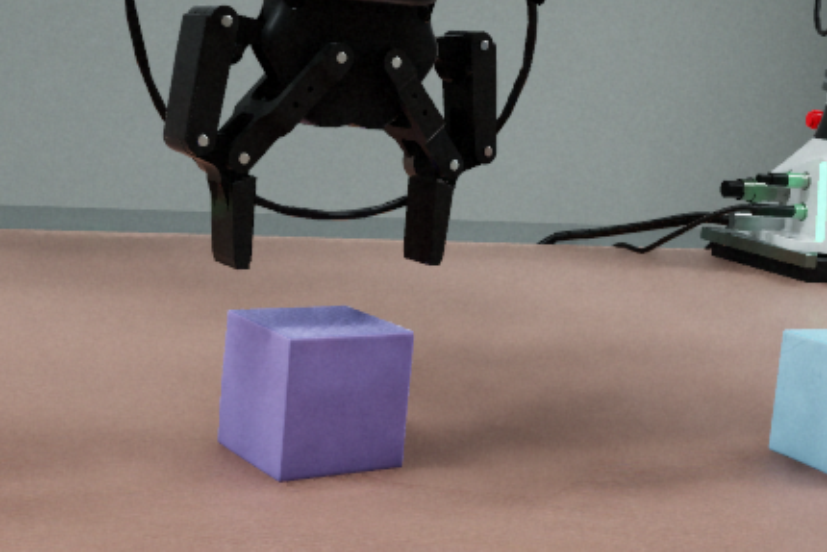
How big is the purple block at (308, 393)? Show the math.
Actual size ≈ 8.3 cm
Opposite edges: (221, 386), (407, 402)
Apparent size = √((407 − 221)² + (402 − 386)²) = 187 px
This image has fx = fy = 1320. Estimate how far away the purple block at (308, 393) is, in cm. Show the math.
Distance = focal length × actual size ÷ apparent size = 1320 × 8.3 ÷ 187 = 58.6 cm
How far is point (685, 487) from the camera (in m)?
0.574
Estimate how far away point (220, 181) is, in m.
0.527
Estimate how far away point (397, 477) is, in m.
0.555
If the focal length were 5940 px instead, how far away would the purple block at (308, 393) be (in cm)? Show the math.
Distance = focal length × actual size ÷ apparent size = 5940 × 8.3 ÷ 187 = 263.6 cm
